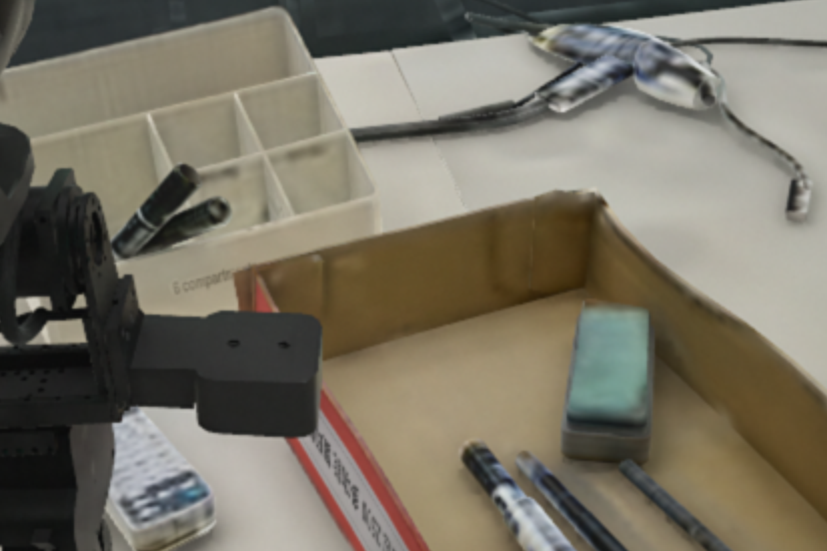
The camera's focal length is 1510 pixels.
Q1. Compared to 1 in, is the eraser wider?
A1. Yep.

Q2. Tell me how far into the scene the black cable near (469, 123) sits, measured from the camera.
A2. 44.1 in.

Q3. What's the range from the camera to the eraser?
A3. 32.2 in.

